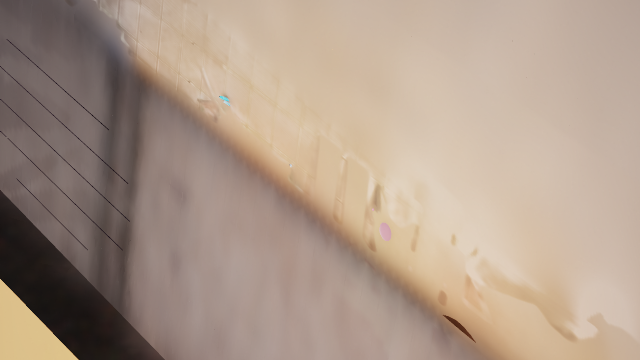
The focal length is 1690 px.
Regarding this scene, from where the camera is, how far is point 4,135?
4.966 meters

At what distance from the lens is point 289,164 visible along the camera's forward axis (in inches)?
148.01

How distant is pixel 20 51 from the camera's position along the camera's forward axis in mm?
4780

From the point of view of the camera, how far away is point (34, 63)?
15.487 ft

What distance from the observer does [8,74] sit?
4.870 m

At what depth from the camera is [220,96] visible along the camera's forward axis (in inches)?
154.64

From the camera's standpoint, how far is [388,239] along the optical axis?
3507 mm
